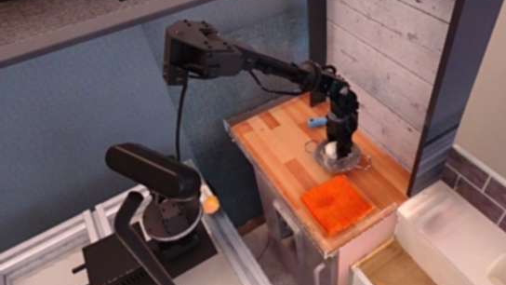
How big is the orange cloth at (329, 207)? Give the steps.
Real size ~ 10.4 cm
Edges: (314, 218), (356, 189)
Apparent size = sqrt((356 - 314)**2 + (218 - 189)**2) = 51 px
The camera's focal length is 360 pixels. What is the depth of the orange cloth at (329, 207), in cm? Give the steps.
Depth = focal length * real size / apparent size = 360 * 10.4 / 51 = 73.4 cm
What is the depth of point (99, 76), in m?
0.694
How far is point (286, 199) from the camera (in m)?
0.684
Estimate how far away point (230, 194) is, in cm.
112.6
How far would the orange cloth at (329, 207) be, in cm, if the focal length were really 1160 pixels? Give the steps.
Depth = focal length * real size / apparent size = 1160 * 10.4 / 51 = 236.5 cm
